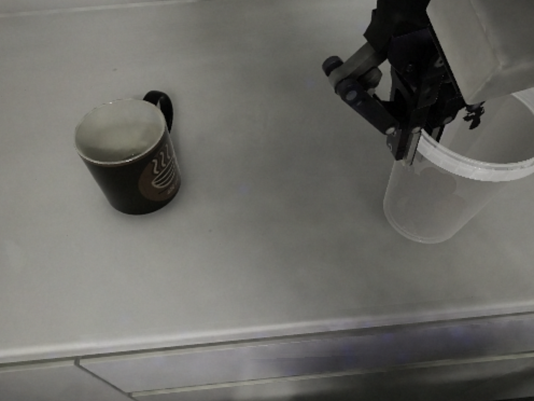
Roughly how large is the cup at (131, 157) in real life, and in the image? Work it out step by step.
True size ≈ 12.4 cm
Edge pixels: (116, 100), (146, 214)
Size in pixels = √((146 − 116)² + (214 − 100)²) = 118 px
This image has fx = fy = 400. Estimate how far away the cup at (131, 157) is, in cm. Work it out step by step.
Distance from the camera = focal length × true size ÷ size in pixels = 400 × 12.4 ÷ 118 = 42.0 cm
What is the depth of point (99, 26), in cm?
66.2
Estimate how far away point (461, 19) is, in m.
0.10
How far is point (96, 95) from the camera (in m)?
0.56
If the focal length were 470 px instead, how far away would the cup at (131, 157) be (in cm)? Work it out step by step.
Distance from the camera = focal length × true size ÷ size in pixels = 470 × 12.4 ÷ 118 = 49.4 cm
